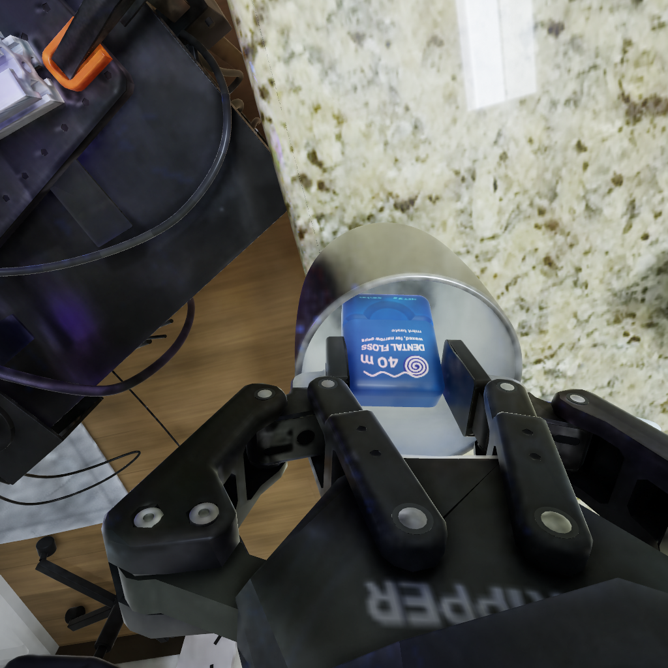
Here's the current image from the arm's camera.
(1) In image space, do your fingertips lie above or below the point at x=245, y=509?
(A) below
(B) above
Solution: B
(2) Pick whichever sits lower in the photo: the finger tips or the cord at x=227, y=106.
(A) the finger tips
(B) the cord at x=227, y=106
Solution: A
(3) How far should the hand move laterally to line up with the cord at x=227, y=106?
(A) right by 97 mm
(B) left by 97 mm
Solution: B
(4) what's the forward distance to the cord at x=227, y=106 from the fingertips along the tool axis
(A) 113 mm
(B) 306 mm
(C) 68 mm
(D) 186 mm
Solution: D
